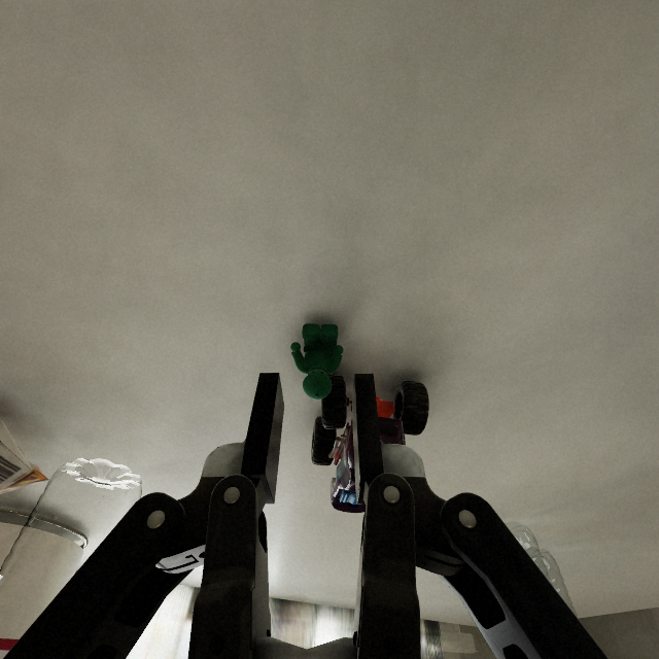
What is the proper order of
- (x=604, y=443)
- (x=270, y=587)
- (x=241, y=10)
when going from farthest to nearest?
(x=270, y=587) → (x=604, y=443) → (x=241, y=10)

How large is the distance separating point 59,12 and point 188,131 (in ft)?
0.124

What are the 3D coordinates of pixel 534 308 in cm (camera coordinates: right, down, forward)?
(9.1, -0.9, 15.6)

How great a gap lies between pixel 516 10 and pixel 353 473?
0.566ft

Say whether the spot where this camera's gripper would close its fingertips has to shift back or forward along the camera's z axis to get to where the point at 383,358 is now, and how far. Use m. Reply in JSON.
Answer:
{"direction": "forward", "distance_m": 0.046}

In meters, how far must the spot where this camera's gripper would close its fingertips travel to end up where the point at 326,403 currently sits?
0.037

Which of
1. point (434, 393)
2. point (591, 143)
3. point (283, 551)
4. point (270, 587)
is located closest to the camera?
point (591, 143)

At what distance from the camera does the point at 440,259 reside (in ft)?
0.459

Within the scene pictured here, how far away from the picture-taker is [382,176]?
118 millimetres

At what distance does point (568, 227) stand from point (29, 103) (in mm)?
182

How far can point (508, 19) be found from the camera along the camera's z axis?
3.58 inches

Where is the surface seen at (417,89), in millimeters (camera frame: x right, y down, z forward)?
(25, -69, 101)

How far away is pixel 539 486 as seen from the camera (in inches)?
11.07

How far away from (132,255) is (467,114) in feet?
0.426

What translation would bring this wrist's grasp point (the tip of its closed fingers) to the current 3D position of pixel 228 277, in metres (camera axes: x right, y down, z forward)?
(-0.038, -0.044, 0.013)

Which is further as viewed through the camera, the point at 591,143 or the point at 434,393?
the point at 434,393

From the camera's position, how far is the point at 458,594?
0.096 m

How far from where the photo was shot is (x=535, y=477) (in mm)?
270

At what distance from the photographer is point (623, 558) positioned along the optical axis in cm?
41.1

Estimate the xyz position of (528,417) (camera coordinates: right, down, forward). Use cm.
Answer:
(12.1, 5.4, 21.5)

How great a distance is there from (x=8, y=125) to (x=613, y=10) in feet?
0.569

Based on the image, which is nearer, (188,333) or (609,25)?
(609,25)

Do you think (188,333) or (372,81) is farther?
(188,333)

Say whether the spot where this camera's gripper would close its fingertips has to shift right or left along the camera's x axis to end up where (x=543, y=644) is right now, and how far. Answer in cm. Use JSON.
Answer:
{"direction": "right", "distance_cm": 4.8}

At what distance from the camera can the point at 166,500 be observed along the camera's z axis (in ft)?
0.299

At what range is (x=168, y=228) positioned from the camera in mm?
132

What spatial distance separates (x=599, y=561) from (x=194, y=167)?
1.905ft
